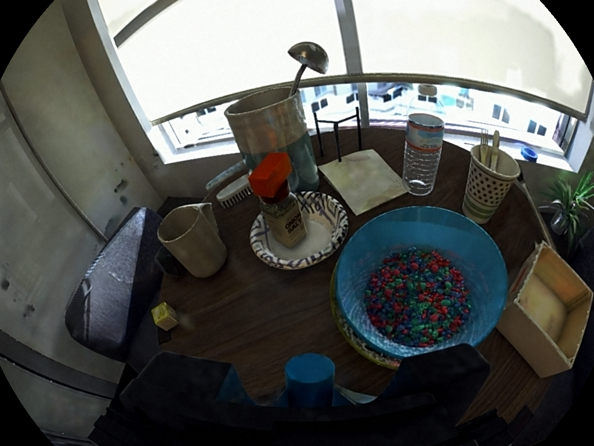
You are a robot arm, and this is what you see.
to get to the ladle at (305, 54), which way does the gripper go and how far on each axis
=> 1mm to the left, 305mm up and 170mm forward to get there.
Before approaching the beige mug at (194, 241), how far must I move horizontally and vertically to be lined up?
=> 157mm to the left and 54mm up, then it's aligned.
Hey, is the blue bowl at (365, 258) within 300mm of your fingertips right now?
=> yes
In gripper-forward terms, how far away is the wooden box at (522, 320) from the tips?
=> 32mm along the approach axis.
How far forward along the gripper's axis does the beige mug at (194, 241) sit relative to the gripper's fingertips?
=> 183mm forward.
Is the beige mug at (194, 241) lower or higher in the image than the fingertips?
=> In the image, the beige mug at (194, 241) appears higher than the fingertips.
